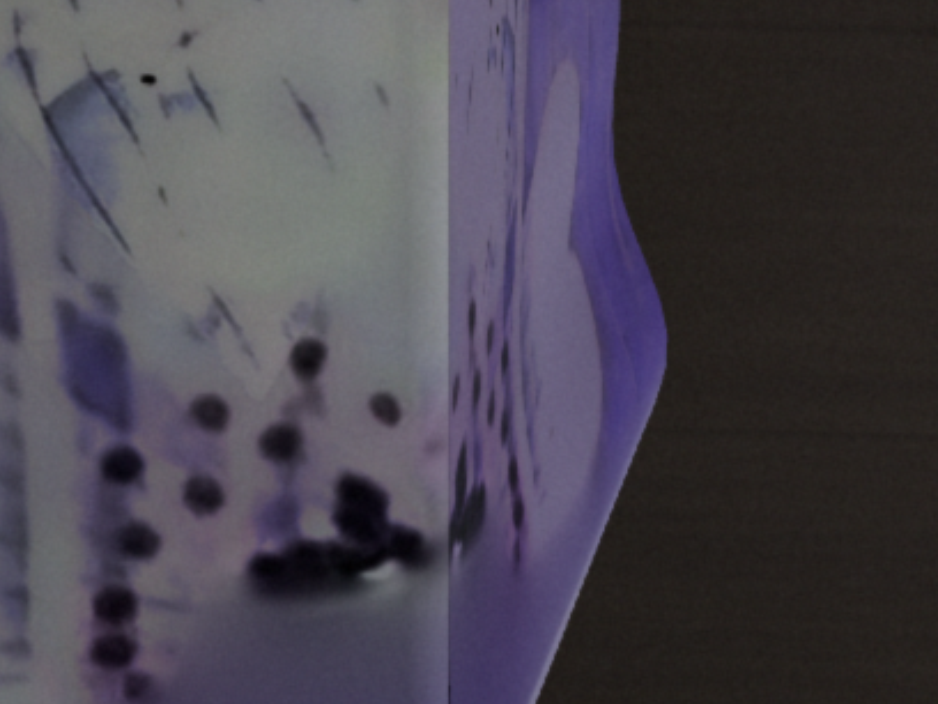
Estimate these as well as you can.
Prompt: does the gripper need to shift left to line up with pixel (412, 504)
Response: Yes.

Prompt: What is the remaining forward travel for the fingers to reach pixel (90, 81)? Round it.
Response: 17 centimeters.

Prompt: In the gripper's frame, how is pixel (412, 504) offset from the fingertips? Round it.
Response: 5 centimeters to the left, 10 centimeters down and 16 centimeters forward.

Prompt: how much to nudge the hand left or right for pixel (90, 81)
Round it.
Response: 9 centimeters to the left.

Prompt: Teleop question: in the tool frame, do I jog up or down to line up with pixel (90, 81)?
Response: Down.

